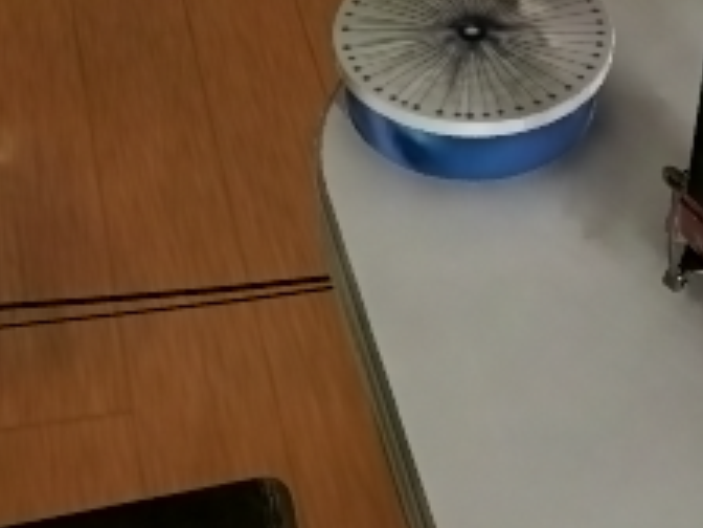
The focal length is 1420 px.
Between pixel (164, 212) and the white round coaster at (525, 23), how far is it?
That's roughly 102.3 centimetres.

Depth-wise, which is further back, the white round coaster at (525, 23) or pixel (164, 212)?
It's pixel (164, 212).

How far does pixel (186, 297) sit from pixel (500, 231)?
About 95.8 centimetres, straight-line.

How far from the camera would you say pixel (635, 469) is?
Estimated at 43.0 centimetres.

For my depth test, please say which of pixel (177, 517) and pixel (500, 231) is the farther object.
Pixel (177, 517) is further.

